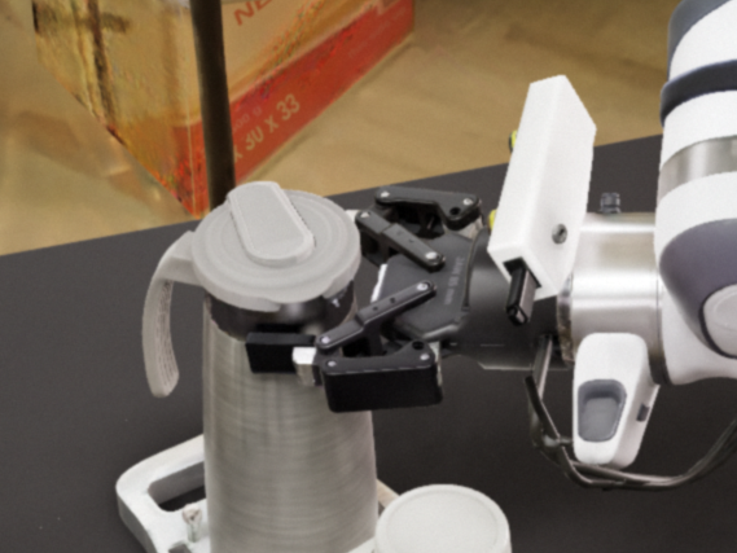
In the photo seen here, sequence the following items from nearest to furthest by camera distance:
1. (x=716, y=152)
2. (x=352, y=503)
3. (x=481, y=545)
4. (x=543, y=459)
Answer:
(x=716, y=152) → (x=481, y=545) → (x=352, y=503) → (x=543, y=459)

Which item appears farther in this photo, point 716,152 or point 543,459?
point 543,459

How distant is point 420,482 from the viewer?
1.747m

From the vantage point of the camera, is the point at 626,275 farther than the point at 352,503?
No

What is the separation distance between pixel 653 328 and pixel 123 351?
0.484 metres

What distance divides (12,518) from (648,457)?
0.379 m

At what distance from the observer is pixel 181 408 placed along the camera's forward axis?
70.93 inches

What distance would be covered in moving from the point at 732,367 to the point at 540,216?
0.435 feet

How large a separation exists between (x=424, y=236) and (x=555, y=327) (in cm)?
13.4

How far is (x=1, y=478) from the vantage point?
1760 millimetres

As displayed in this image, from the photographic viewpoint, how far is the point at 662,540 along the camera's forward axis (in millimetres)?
1705

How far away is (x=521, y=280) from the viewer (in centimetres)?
139.9

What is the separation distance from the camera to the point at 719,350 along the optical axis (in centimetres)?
142.2

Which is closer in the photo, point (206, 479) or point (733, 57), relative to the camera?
point (733, 57)

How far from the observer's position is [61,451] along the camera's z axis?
1.776m

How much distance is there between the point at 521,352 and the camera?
1.492m

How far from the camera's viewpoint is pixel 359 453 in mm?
1590

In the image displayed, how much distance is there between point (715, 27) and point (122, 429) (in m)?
0.535

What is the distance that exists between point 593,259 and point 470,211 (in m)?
0.111

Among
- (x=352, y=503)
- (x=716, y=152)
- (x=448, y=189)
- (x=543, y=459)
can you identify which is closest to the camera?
(x=716, y=152)

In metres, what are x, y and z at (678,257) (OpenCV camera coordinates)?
(0.145, -0.009, 1.378)

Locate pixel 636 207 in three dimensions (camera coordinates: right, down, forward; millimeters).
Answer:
(176, -45, 1935)

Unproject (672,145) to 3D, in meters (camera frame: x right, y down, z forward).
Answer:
(0.145, -0.062, 1.404)
